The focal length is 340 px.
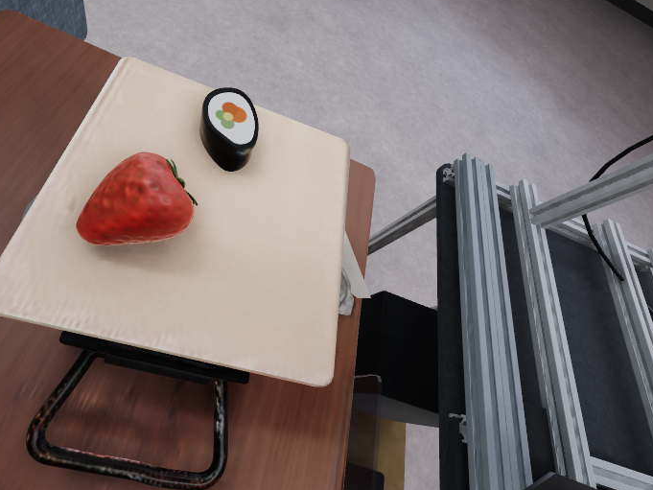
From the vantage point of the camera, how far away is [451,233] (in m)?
0.435

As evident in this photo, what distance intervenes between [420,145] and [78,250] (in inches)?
63.23

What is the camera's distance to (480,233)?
398 millimetres

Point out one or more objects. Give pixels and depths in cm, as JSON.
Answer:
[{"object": "black drawer handle", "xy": [48, 452], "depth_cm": 16.1}, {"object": "red strawberry", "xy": [150, 205], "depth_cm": 11.8}]

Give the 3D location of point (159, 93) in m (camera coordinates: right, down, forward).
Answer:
(-0.098, -0.089, 0.178)

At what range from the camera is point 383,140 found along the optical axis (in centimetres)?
148.8

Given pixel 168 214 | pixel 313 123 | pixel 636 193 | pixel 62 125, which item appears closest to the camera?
pixel 168 214

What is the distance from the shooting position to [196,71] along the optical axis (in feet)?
3.806

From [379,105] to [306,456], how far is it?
1550 millimetres

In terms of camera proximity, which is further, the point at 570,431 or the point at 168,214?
the point at 570,431

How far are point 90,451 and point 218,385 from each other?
0.284 ft

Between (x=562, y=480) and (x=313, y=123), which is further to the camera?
(x=313, y=123)

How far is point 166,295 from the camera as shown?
0.481 ft

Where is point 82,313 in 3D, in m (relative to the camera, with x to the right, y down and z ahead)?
(-0.101, 0.028, 0.129)

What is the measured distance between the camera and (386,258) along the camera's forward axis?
4.155 feet

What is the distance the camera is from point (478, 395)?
32.4 cm

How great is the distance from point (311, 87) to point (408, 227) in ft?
3.510

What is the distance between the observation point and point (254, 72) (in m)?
1.293
